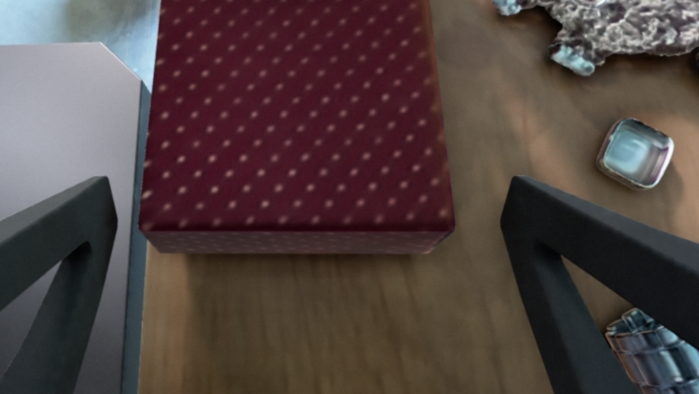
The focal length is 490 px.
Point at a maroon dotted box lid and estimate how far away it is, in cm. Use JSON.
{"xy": [246, 28], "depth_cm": 11.8}
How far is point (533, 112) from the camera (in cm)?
15.3
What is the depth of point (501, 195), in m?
0.144
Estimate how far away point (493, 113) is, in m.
0.153
